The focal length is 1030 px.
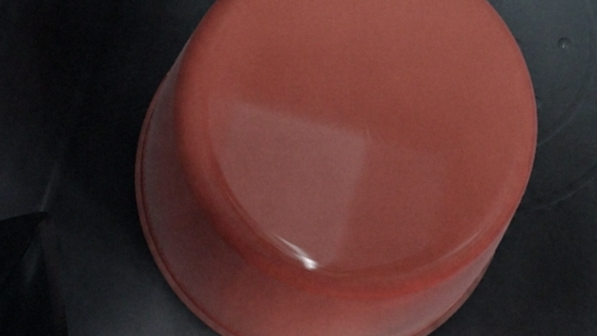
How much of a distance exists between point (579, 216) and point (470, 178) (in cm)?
5.2

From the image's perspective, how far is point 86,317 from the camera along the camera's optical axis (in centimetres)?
15.6

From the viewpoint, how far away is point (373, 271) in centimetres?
11.7

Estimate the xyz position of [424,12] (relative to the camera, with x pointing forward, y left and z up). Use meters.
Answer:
(0.124, -0.015, 0.019)

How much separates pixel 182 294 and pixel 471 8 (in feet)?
0.20

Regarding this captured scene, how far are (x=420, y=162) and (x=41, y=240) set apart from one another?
2.39 inches

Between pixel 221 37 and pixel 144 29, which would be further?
pixel 144 29

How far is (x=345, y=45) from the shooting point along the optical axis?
122mm

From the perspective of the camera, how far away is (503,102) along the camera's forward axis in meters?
0.12

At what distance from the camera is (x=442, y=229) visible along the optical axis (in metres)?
0.12

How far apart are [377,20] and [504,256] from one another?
0.06 metres

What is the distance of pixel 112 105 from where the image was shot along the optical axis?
0.532 ft

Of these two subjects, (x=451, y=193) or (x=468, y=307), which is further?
(x=468, y=307)

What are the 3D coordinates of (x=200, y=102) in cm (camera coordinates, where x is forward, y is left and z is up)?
(11.9, 1.1, 0.8)

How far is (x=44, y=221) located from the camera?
0.07m

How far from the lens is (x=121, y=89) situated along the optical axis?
0.16m

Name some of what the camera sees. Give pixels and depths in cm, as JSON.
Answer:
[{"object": "red cup", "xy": [278, 218], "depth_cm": 11.7}]

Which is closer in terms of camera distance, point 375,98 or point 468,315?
point 375,98
